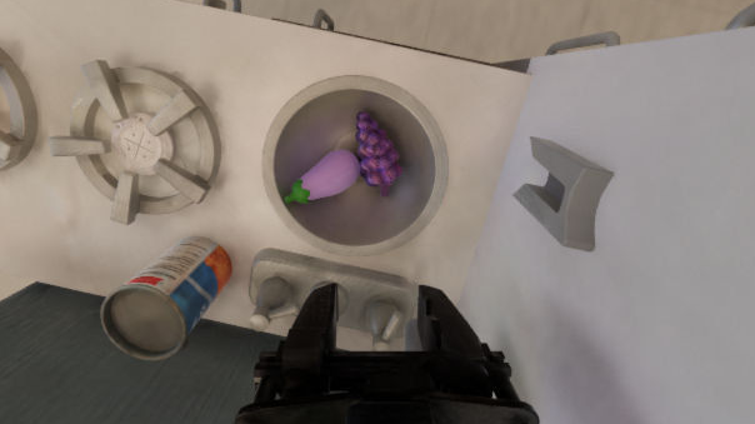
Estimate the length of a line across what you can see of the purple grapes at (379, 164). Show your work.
Actual size ~ 7.8 cm
Endpoints: (374, 120), (384, 197)
Size in the image = sqrt((384 - 374)**2 + (197 - 120)**2) = 78 px
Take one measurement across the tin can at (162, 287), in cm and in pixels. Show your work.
Actual size ~ 6.2 cm
Endpoints: (146, 266), (192, 327)
Size in the image = sqrt((192 - 146)**2 + (327 - 266)**2) = 76 px
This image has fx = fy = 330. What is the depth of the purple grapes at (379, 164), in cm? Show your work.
Depth = focal length * actual size / size in the image = 330 * 7.8 / 78 = 33.0 cm
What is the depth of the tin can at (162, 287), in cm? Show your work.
Depth = focal length * actual size / size in the image = 330 * 6.2 / 76 = 26.9 cm
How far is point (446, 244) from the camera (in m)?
0.304
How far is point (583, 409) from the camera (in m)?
0.144
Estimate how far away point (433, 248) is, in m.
0.306
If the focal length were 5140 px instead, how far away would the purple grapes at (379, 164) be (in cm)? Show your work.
Depth = focal length * actual size / size in the image = 5140 * 7.8 / 78 = 514.0 cm
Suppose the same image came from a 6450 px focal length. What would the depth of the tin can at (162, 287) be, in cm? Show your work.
Depth = focal length * actual size / size in the image = 6450 * 6.2 / 76 = 526.2 cm
